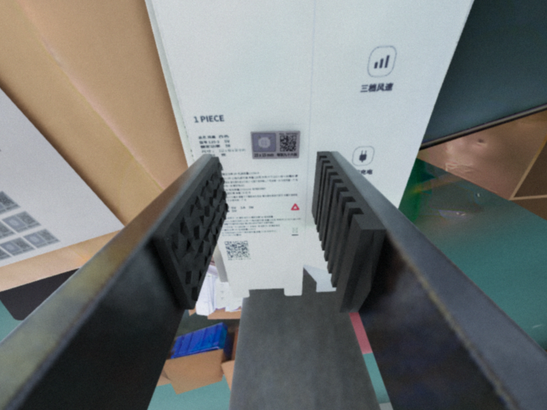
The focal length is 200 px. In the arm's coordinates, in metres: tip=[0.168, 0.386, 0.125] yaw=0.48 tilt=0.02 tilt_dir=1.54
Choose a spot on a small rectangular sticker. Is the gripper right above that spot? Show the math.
Small rectangular sticker: pixel (290, 150)
Spot straight below the gripper: (271, 150)
Gap right in the picture ≈ 0.010 m
Gap up in the picture ≈ 0.000 m
Picture right, in the arm's axes = (cos(yaw), sin(yaw)) = (cos(0.48), sin(0.48)) = (0.887, 0.462)
Picture up, in the arm's axes = (-sin(yaw), cos(yaw)) = (-0.462, 0.887)
Move = gap right × picture right + gap up × picture up = 0.010 × (0.887, 0.462) + 0.000 × (-0.462, 0.887) = (0.009, 0.005) m
Target = tip + move = (0.168, 0.386) + (0.009, 0.005) = (0.177, 0.391) m
Distance to move = √(0.009² + 0.005²) = 0.010 m
Lined up (within 0.02 m)? 0.010 < 0.02, so yes
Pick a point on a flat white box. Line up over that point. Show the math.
Flat white box: pixel (177, 108)
Spot straight below the gripper: (271, 150)
Gap right in the picture ≈ -0.049 m
Gap up in the picture ≈ 0.021 m
Picture right, in the arm's axes = (cos(yaw), sin(yaw)) = (cos(0.48), sin(0.48)) = (0.887, 0.462)
Picture up, in the arm's axes = (-sin(yaw), cos(yaw)) = (-0.462, 0.887)
Move = gap right × picture right + gap up × picture up = -0.049 × (0.887, 0.462) + 0.021 × (-0.462, 0.887) = (-0.053, -0.004) m
Target = tip + move = (0.168, 0.386) + (-0.053, -0.004) = (0.115, 0.382) m
Distance to move = √((-0.053)² + (-0.004)²) = 0.053 m
Lined up to begin with (within 0.02 m)? 0.053 ≥ 0.02, so no
